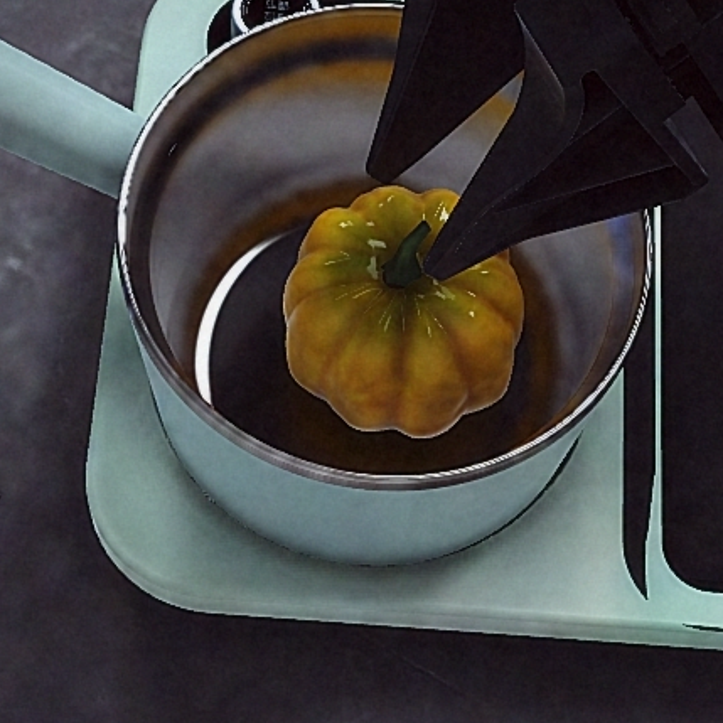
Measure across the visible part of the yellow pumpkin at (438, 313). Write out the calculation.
True span ~ 7.9 cm
Endpoints: (283, 303), (523, 319)
Apparent span = sqrt((523 - 283)**2 + (319 - 303)**2) = 241 px
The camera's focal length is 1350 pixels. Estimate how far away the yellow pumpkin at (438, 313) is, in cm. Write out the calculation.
Depth = focal length * true span / apparent span = 1350 * 7.9 / 241 = 44.3 cm
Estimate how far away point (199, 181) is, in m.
0.442
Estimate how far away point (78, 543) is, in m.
0.506
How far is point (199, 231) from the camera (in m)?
0.468
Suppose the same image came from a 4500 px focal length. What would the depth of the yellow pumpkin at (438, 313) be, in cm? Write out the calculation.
Depth = focal length * true span / apparent span = 4500 * 7.9 / 241 = 147.5 cm
